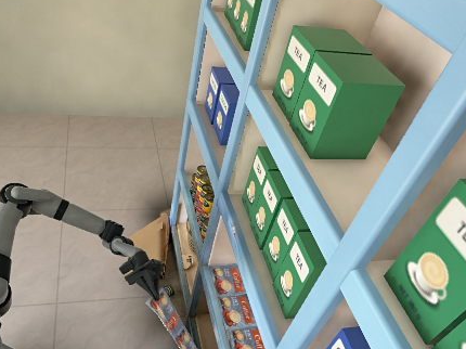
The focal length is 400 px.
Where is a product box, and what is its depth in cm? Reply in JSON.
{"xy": [337, 104], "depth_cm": 73.7}
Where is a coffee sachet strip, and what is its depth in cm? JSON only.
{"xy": [173, 321], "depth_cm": 114.8}
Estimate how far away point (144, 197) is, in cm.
246.4
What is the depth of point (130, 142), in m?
2.849
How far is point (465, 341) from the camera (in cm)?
48.1
